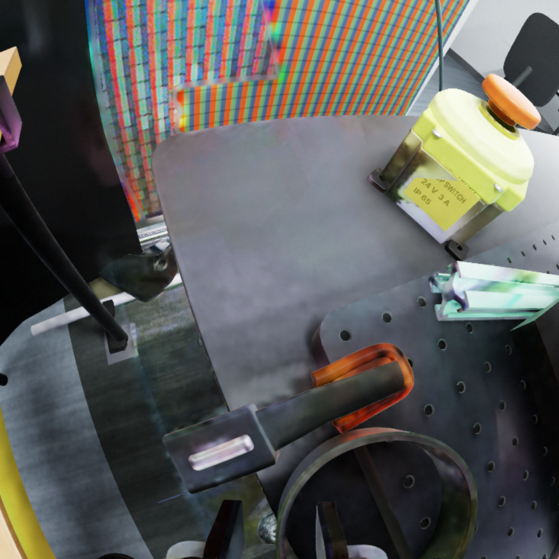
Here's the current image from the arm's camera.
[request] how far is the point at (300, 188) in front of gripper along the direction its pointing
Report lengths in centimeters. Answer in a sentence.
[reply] Along the gripper's pointing direction, the point at (300, 188) lies ahead of the fingertips by 7.0 cm.
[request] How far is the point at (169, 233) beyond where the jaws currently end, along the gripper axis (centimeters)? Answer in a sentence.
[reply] Ignoring sideways offset, the point at (169, 233) is ahead of the fingertips along the gripper's pointing direction by 4.2 cm.
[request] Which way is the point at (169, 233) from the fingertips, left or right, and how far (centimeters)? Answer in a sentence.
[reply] The lateral move that lines the hand up with the point at (169, 233) is 5.7 cm to the left.
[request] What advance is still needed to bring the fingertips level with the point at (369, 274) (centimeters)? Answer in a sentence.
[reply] Measured along the approach axis, the fingertips are short of the point at (369, 274) by 6.2 cm.
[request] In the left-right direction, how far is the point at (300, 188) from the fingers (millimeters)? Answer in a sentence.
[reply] The arm's lateral step to align the jaws with the point at (300, 188) is 11 mm to the right.
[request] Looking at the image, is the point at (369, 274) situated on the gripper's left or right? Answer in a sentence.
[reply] In the photo, the point at (369, 274) is found to the right of the gripper.
